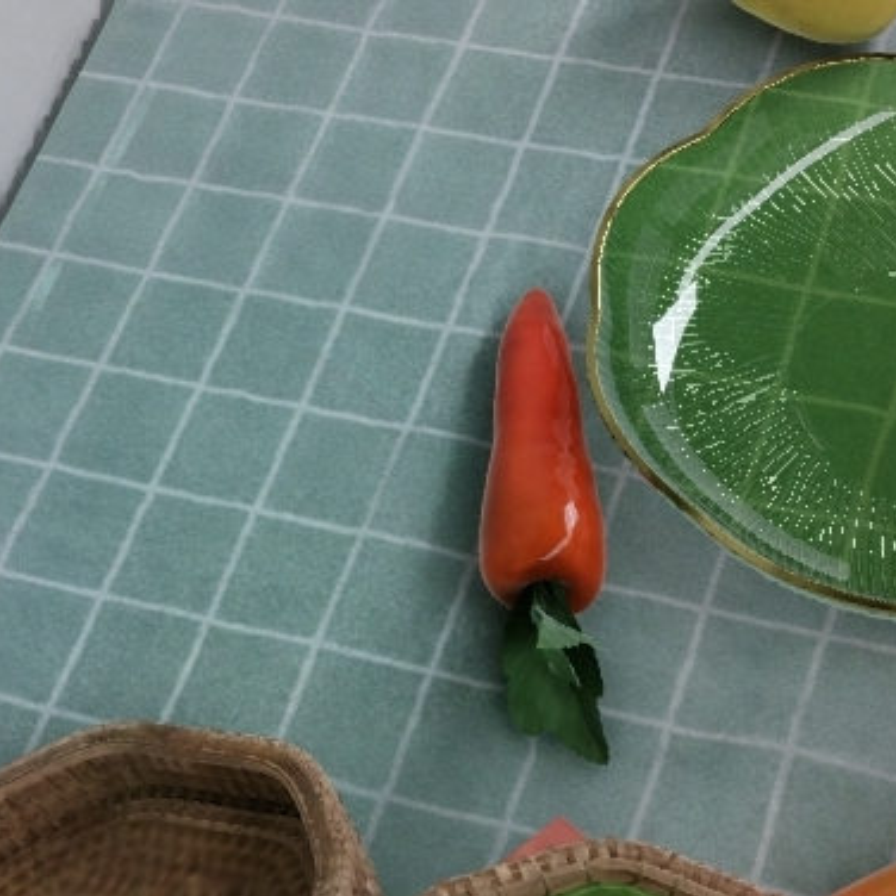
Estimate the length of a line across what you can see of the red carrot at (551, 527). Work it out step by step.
True size ~ 4.1 cm
Edge pixels: (478, 530), (605, 525)
Size in pixels = sqrt((605 - 478)**2 + (530 - 525)**2) = 127 px
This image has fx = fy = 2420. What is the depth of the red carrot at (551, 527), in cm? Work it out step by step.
Distance from the camera = focal length * true size / size in pixels = 2420 * 4.1 / 127 = 78.1 cm
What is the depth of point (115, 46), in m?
0.982
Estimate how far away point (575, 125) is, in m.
0.923
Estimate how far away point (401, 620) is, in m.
0.802
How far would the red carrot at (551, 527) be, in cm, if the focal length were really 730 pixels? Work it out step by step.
Distance from the camera = focal length * true size / size in pixels = 730 * 4.1 / 127 = 23.6 cm
